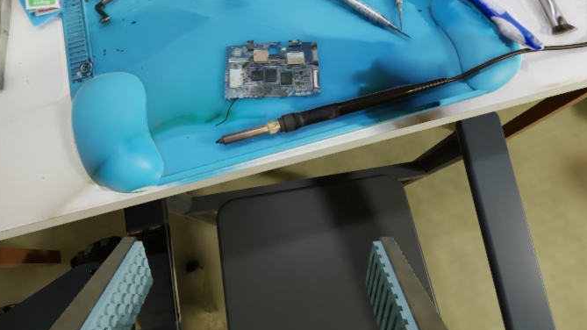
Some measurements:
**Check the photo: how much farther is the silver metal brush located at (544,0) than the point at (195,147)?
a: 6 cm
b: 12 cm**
a

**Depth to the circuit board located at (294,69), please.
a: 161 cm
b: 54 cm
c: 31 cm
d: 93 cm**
c

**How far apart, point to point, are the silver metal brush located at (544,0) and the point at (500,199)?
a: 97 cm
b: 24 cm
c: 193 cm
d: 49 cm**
b

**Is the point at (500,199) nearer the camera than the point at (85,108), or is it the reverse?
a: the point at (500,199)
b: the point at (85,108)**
b

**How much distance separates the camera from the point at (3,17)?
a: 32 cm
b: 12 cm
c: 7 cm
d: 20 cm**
a

